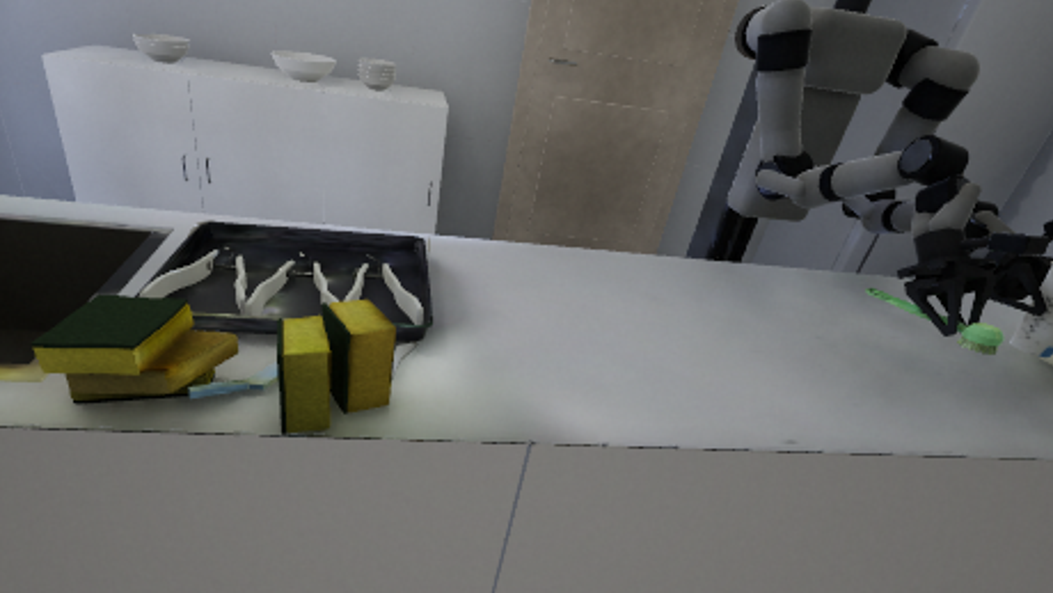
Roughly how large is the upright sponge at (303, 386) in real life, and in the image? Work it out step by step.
Actual size: about 11.2 cm
Opposite edges: (303, 318), (303, 432)
Apparent size = 432 - 318 = 114 px
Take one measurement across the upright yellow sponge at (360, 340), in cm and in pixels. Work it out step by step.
Actual size: about 11.5 cm
Opposite edges: (356, 299), (367, 409)
Apparent size = sqrt((367 - 356)^2 + (409 - 299)^2) = 111 px
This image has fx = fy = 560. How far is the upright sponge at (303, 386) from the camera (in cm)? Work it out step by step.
Depth = focal length * actual size / apparent size = 560 * 11.2 / 114 = 55.0 cm
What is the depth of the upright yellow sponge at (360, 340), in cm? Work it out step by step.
Depth = focal length * actual size / apparent size = 560 * 11.5 / 111 = 58.0 cm
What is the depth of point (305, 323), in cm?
54.9
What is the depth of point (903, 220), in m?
1.096
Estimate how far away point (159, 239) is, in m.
0.870
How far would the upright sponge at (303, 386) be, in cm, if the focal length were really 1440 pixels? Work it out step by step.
Depth = focal length * actual size / apparent size = 1440 * 11.2 / 114 = 141.5 cm
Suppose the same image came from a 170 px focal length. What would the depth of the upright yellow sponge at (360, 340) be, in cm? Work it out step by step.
Depth = focal length * actual size / apparent size = 170 * 11.5 / 111 = 17.6 cm
